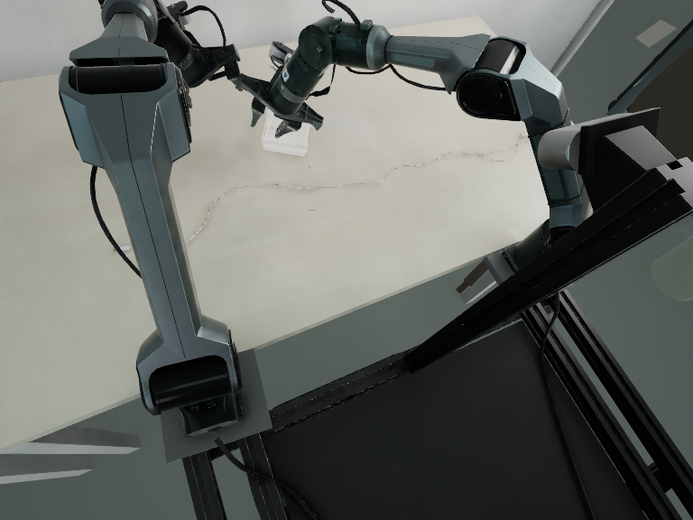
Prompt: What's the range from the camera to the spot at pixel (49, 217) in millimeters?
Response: 648 mm

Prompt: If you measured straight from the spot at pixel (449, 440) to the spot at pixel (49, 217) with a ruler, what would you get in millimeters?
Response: 755 mm

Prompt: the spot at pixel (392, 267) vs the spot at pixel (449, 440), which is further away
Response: the spot at pixel (392, 267)

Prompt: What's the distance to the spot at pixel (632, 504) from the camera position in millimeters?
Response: 602 mm

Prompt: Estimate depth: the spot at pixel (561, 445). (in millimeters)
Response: 625 mm

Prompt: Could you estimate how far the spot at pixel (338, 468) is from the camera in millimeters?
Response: 558 mm

